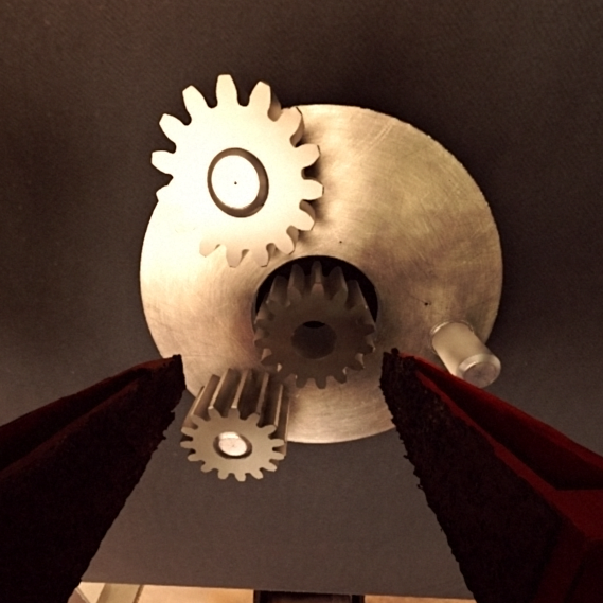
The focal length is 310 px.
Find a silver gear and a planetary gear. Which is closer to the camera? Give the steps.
Silver gear: at (189, 170), depth ≈ 7.4 cm
Planetary gear: at (344, 312), depth ≈ 9.9 cm
Compare the depths: 7.4 < 9.9
Closer: silver gear
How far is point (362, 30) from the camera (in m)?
0.085
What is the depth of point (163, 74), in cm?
9.1
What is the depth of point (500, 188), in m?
0.102
